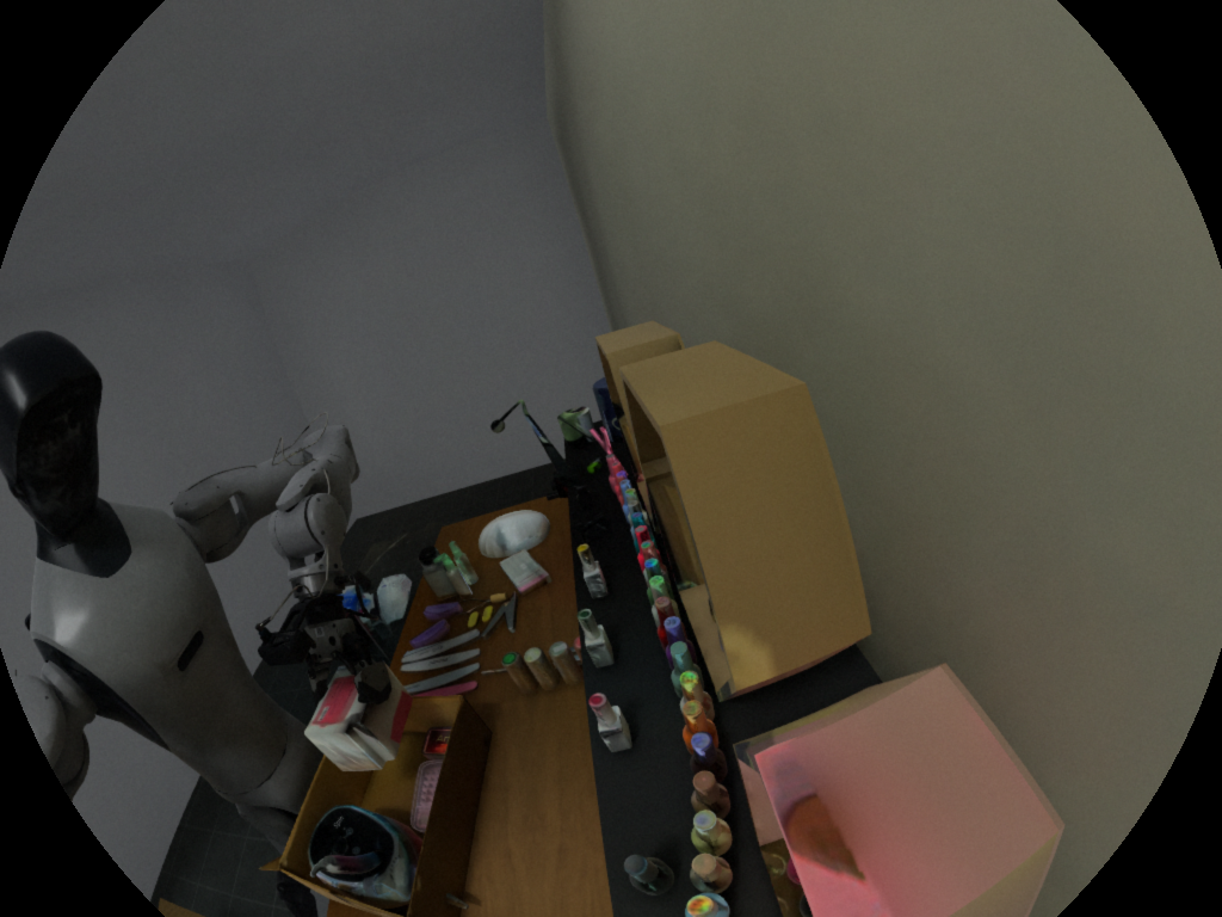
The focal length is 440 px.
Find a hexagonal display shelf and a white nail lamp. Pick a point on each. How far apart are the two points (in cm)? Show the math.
Hexagonal display shelf: pixel (866, 788), depth ≈ 12.6 cm
White nail lamp: pixel (508, 525), depth ≈ 105.7 cm
Gap across the image ≈ 36.0 cm
Depth gap = 105.7 − 12.6 = 93.1 cm
Total distance = √(gap across the image² + depth gap²) = √(36.0² + 93.1²) = 99.8 cm
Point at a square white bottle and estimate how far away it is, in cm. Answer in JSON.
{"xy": [596, 645], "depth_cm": 44.5}
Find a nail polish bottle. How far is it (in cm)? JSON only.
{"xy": [704, 759], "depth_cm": 28.4}
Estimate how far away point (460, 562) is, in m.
0.936
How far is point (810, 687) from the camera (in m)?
0.361
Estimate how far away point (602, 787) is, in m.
0.326
